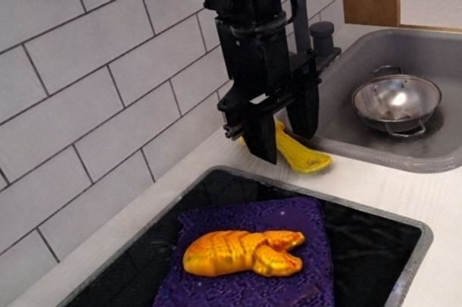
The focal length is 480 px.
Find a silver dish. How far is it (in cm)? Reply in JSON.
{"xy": [395, 103], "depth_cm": 54.2}
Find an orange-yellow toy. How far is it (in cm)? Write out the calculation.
Position in the image: (229, 250)
Opposite edges: (184, 253), (288, 253)
Apparent size = 288 - 184 = 104 px
Physical size ≈ 6.5 cm
Distance = focal length × physical size / apparent size = 480 × 6.5 / 104 = 30.0 cm
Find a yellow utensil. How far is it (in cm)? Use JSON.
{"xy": [302, 154], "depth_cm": 39.9}
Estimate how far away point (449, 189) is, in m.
0.34
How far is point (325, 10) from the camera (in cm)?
58.0
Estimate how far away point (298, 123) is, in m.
0.40
